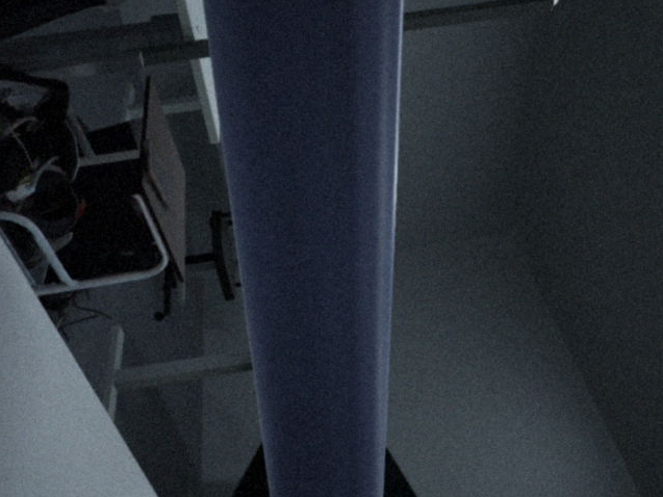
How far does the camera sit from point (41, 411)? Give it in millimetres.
385 millimetres
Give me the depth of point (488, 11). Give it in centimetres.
143.5 centimetres
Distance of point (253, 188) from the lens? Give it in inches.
0.9 inches
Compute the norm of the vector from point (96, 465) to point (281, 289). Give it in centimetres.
48.9 centimetres
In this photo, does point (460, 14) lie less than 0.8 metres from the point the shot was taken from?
Nope
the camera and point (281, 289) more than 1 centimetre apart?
Yep
